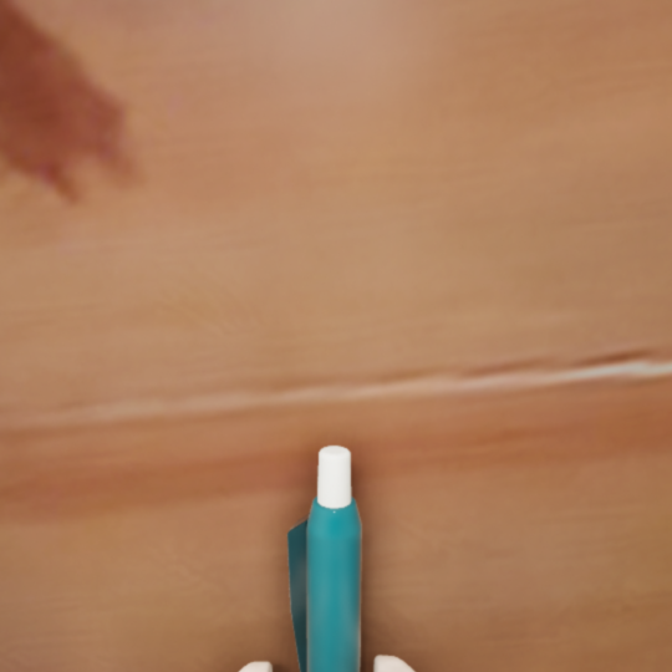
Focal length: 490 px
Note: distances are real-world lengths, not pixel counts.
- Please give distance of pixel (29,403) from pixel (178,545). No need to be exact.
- They're about 4 centimetres apart.
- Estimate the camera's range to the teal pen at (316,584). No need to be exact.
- The teal pen at (316,584) sits about 9 centimetres away.
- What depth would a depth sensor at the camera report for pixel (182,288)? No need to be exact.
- 9 centimetres or so.
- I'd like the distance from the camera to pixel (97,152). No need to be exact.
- Its depth is about 9 centimetres.
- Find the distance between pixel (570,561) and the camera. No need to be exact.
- Its depth is about 10 centimetres.
